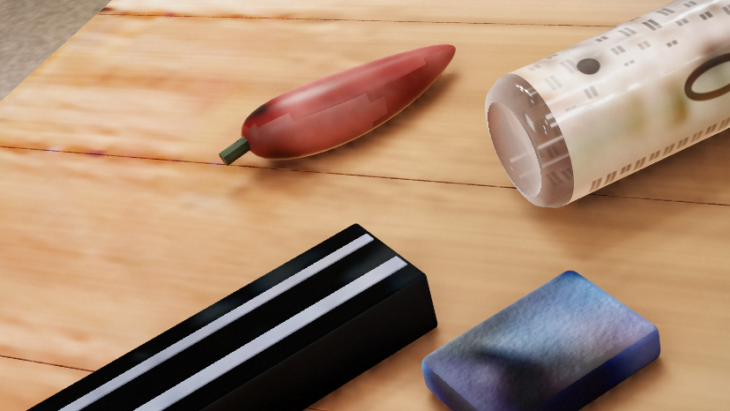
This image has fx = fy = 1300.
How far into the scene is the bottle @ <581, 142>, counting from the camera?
56.5 cm
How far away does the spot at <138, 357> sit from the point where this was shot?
53.3 cm
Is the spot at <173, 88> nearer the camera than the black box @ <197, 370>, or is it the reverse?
The black box @ <197, 370>
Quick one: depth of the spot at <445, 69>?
72.9 cm
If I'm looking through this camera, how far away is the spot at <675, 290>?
54.1 cm
